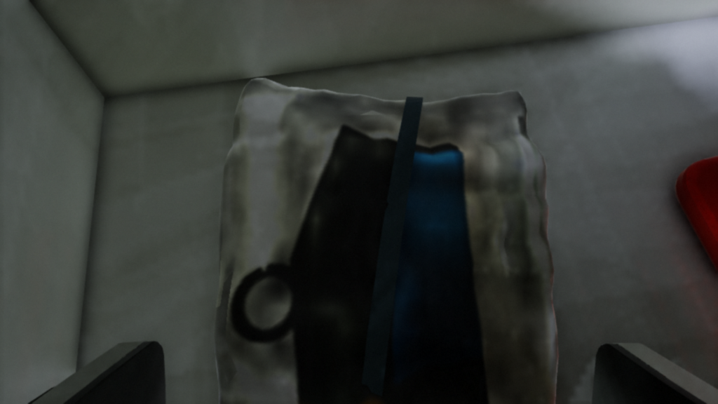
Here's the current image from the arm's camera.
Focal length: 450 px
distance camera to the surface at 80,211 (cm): 16.6
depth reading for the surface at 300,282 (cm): 9.9
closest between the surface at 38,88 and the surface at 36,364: surface at 36,364
